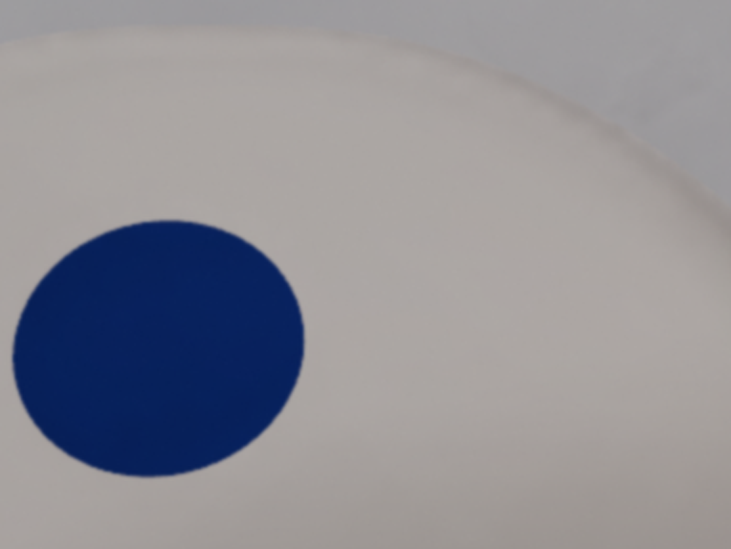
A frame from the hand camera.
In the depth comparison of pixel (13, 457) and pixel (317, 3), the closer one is pixel (13, 457).
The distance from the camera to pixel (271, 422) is 7.9 cm.
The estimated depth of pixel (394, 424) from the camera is 7.9 cm.
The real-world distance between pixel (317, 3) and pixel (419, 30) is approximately 2.0 cm.
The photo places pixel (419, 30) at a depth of 24.9 cm.
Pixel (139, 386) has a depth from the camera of 8.0 cm.
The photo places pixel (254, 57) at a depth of 9.2 cm.
